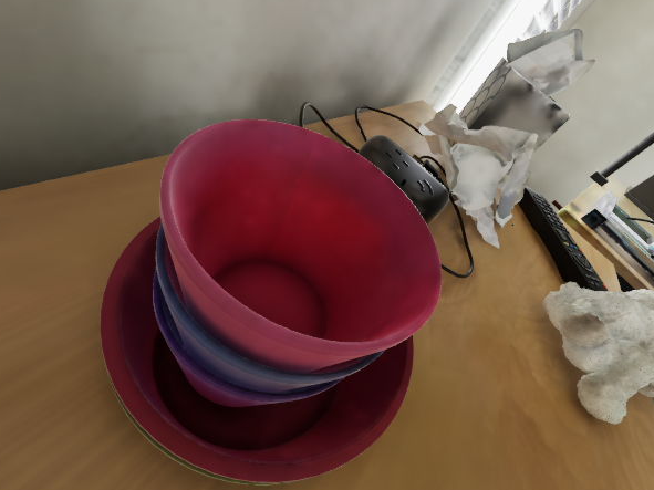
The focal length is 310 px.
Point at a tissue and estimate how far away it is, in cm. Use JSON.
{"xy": [562, 58], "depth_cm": 42.1}
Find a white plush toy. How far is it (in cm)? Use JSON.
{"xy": [627, 339], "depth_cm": 28.3}
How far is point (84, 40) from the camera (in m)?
0.17
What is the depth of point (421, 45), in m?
0.49
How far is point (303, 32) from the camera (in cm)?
28.6
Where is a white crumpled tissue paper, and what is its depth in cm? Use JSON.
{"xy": [469, 159], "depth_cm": 34.1}
